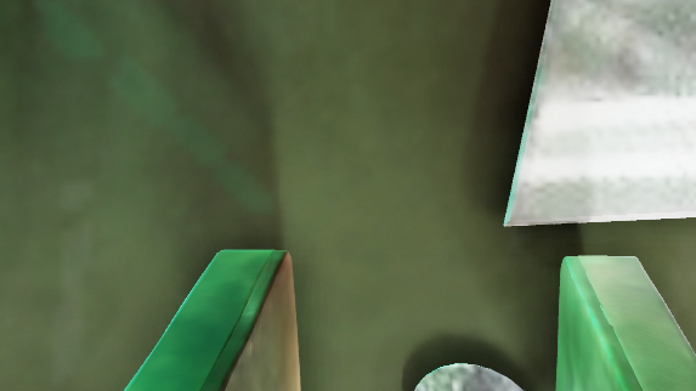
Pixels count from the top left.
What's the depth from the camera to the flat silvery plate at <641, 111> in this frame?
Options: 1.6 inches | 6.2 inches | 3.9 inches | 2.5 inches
3.9 inches

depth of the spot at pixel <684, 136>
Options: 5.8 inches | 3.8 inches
3.8 inches

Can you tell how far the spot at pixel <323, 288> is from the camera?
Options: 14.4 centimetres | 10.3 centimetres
10.3 centimetres

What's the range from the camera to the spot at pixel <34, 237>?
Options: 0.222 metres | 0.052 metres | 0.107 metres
0.107 metres

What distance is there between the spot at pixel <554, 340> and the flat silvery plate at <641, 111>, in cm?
2.6 centimetres.

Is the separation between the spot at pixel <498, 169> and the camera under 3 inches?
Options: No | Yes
No

